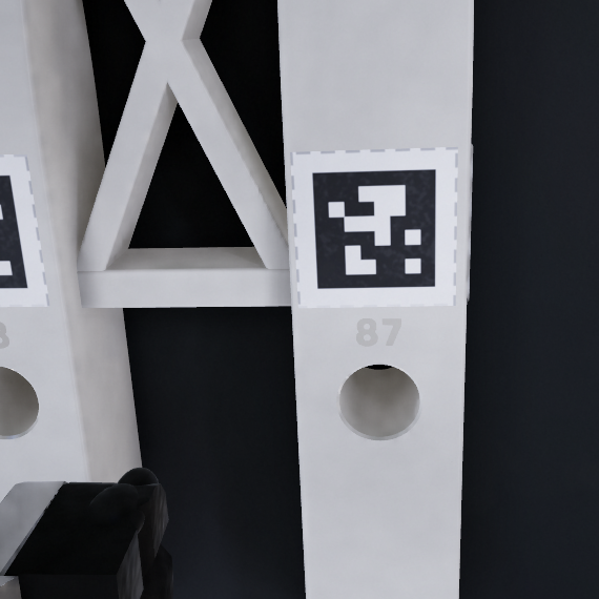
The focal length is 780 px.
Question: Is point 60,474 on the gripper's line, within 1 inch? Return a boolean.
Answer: false

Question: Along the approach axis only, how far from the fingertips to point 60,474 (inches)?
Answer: about 2 inches

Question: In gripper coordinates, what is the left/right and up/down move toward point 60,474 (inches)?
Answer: left 2 inches, then down 1 inch

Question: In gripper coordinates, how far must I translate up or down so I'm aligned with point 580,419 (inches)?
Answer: down 1 inch

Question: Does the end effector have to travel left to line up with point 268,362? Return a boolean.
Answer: true

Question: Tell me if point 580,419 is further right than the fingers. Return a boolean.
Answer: true

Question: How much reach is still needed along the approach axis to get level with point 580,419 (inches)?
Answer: about 3 inches

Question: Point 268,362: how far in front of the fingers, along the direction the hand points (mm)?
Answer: about 87 millimeters

